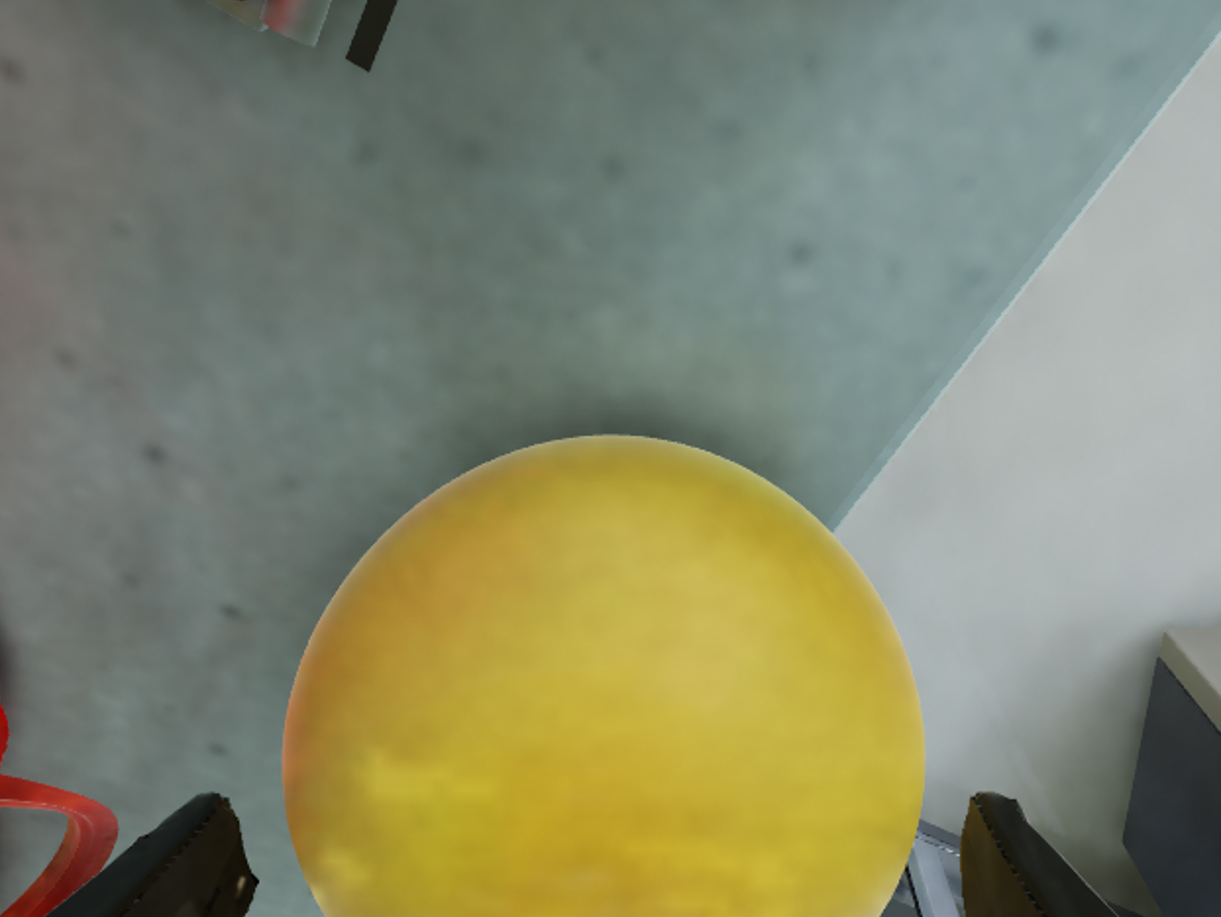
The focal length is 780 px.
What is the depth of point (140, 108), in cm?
11.0
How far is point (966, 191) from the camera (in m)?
0.114
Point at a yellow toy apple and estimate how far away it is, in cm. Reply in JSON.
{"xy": [633, 650], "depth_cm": 7.2}
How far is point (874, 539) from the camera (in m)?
1.059
